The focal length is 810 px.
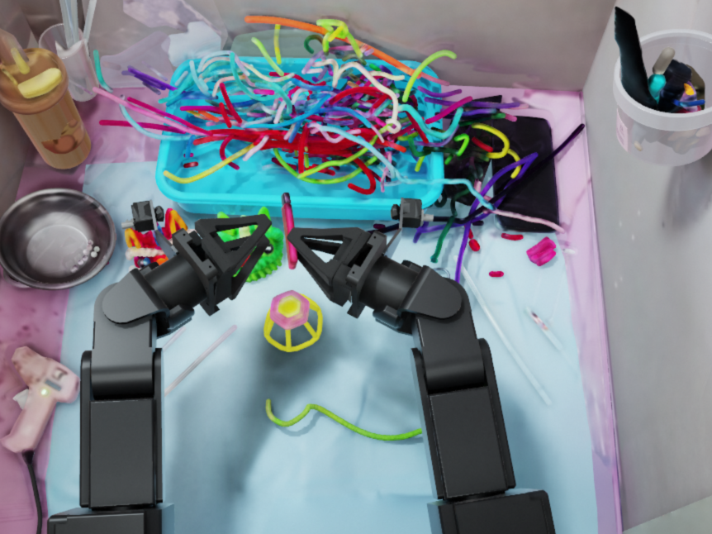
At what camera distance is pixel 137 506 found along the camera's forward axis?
0.762 m

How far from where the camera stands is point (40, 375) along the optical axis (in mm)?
974

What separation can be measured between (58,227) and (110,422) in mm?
400

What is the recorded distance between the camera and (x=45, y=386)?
0.969 m

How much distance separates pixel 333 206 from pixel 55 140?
0.374 m

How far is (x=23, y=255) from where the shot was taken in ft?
3.417

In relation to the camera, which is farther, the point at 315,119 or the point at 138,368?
the point at 315,119

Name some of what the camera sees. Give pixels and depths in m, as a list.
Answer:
- pink glue gun [62,387]: 0.970 m
- red bar [287,214]: 0.891 m
- long black pipe cleaner [542,162]: 1.115 m

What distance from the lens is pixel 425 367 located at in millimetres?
802

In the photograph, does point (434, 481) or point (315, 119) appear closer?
point (434, 481)

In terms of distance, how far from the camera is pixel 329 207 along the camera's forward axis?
1.035 meters

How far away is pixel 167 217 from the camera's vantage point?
1.027 meters

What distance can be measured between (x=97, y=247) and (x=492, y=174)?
1.769 ft

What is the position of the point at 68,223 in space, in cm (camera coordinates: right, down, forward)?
(-38.4, -5.8, 107.6)

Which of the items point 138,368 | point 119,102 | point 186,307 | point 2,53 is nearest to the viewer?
point 138,368

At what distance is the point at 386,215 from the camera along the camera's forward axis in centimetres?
107.5

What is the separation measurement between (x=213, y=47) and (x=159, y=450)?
22.98 inches

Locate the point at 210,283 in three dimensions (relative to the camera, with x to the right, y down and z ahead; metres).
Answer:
(-0.148, 0.017, 0.820)
